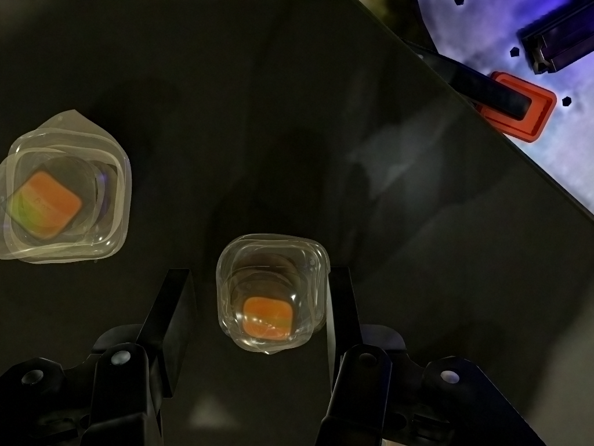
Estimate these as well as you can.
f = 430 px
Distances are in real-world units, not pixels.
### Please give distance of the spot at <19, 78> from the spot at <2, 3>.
approximately 0.022 metres

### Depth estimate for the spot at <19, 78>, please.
approximately 0.139 metres

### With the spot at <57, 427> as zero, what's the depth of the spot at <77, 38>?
approximately 0.034 metres

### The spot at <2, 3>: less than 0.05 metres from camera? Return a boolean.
false

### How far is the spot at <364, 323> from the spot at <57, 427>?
approximately 0.104 metres

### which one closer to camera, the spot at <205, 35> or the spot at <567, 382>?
the spot at <205, 35>

